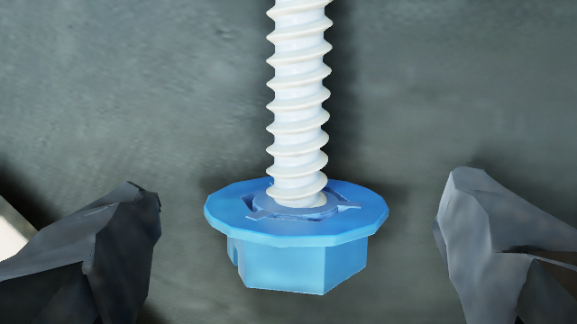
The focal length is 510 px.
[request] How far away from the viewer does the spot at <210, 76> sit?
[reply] Its depth is about 101 mm.
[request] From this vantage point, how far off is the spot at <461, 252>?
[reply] I'd say 86 mm.
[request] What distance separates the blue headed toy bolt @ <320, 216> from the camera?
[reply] About 89 mm from the camera.
